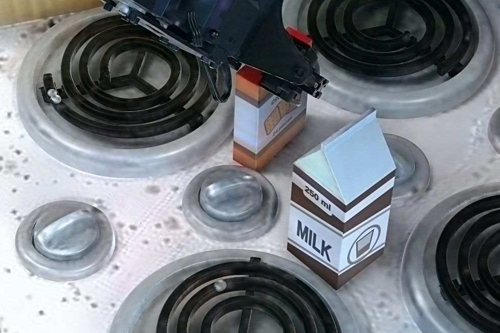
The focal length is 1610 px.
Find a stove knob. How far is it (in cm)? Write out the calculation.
Location: (238, 192)
Opposite edges: (199, 195), (262, 195)
Size in the image = 262 - 199 = 63 px
Actual size: about 3.5 cm
Depth = focal length * actual size / size in the image = 1610 * 3.5 / 63 = 89.4 cm
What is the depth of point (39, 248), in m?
0.875
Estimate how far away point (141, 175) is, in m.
0.924
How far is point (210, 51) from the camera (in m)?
0.754
